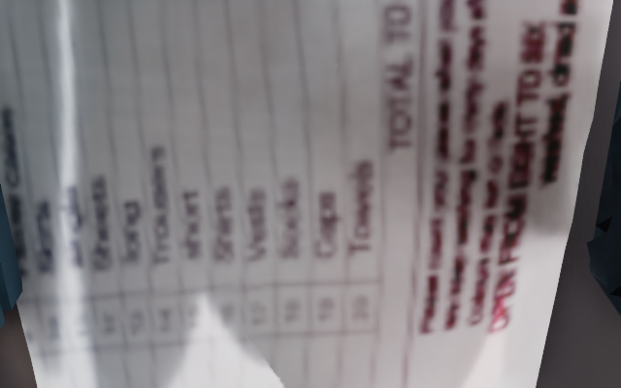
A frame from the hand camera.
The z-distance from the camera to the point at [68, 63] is eight centimetres.
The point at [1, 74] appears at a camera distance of eight centimetres.
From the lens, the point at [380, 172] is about eight centimetres away.
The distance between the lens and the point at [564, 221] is nine centimetres.
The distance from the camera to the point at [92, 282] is eight centimetres.
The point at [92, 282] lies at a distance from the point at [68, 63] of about two centimetres.
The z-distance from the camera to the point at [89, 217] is eight centimetres.
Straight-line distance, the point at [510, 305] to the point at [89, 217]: five centimetres.
